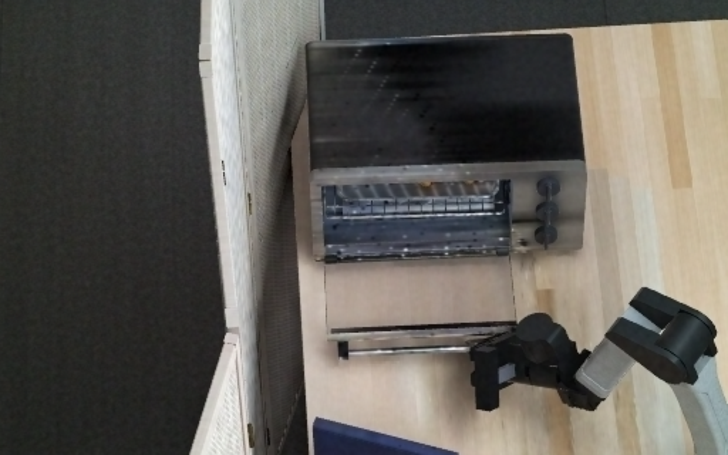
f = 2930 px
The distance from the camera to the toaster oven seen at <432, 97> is 4.47 m.
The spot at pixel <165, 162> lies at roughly 5.63 m from the camera.
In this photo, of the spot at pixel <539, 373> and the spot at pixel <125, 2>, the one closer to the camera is the spot at pixel <539, 373>.
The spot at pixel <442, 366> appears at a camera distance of 4.46 m.
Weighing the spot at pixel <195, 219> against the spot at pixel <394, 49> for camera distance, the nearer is the spot at pixel <394, 49>.
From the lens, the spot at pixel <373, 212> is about 4.54 m away.
